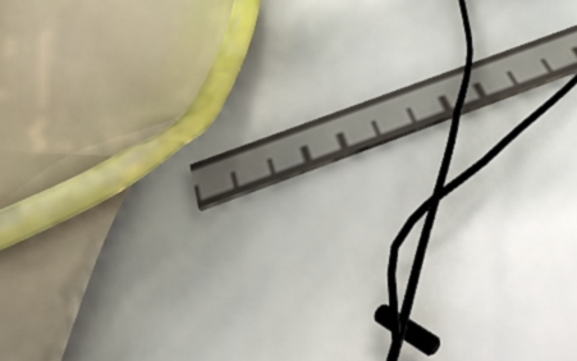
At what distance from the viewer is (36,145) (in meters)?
0.15

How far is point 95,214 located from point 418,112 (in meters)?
0.09

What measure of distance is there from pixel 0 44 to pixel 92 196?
45mm

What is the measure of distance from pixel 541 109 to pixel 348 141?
2.27 inches

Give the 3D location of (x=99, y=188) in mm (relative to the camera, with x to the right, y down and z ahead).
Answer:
(-41, 2, 145)

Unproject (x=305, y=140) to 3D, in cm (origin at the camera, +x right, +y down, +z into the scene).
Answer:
(0.6, -1.2, 18.1)

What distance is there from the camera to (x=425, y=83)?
0.590ft

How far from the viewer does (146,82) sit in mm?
165

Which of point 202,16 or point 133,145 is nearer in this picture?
point 133,145

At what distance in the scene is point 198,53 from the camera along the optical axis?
0.574 feet

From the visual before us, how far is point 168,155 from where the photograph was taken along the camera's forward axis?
15.3 centimetres

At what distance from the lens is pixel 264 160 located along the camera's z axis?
0.18 meters

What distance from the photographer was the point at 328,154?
0.579 feet

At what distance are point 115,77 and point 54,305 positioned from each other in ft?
0.19

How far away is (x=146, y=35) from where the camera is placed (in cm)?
17.5
